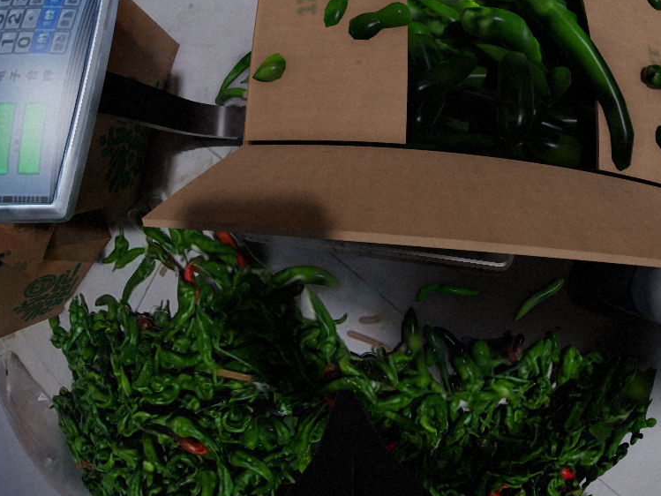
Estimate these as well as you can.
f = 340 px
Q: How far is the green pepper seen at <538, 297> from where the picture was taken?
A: 0.430 metres
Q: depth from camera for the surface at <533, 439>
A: 0.437 metres
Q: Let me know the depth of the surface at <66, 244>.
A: 0.447 metres
